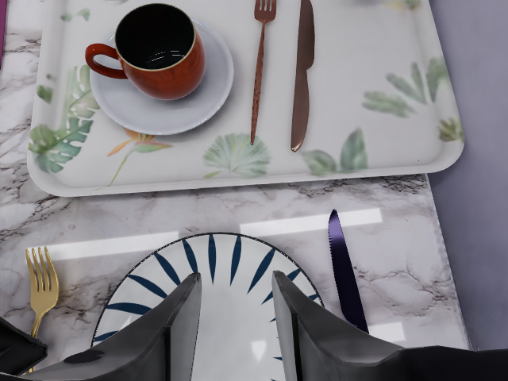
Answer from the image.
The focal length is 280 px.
Query: How far in front of the tool tip does the orange-red cup sit along the approach axis, ignoring sideways offset? Measure in cm.
Result: Looks like 26.5 centimetres.
Query: In the direction the fingers point, how far is the copper fork at [262, 18] ahead of the jaws? Measure in cm.
Result: 31.8 centimetres or so.
Query: In gripper-forward terms, how far away is the point at [433, 225] from the tips? Measure in cm.
Result: Around 11.1 centimetres to go.
Query: The copper fork at [262, 18] left of the gripper? Reply YES or NO.
Result: NO.
